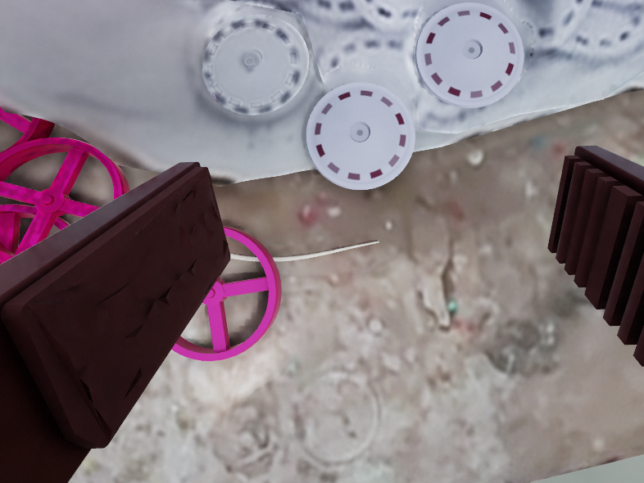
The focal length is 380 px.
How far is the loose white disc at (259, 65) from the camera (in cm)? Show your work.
Actual size ≈ 5.2 cm
Edge pixels: (202, 65), (308, 65)
Apparent size = 308 - 202 = 106 px
Distance = focal length · actual size / apparent size = 380 · 5.2 / 106 = 18.6 cm
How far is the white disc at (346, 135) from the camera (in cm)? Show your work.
Actual size ≈ 5.2 cm
Edge pixels: (305, 135), (415, 135)
Apparent size = 415 - 305 = 110 px
Distance = focal length · actual size / apparent size = 380 · 5.2 / 110 = 18.0 cm
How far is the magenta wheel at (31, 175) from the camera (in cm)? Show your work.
Actual size ≈ 3.9 cm
Edge pixels: (15, 146), (56, 219)
Apparent size = √((56 - 15)² + (219 - 146)²) = 84 px
Distance = focal length · actual size / apparent size = 380 · 3.9 / 84 = 17.6 cm
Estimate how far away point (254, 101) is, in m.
0.181
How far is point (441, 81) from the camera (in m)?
0.181
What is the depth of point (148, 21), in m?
0.173
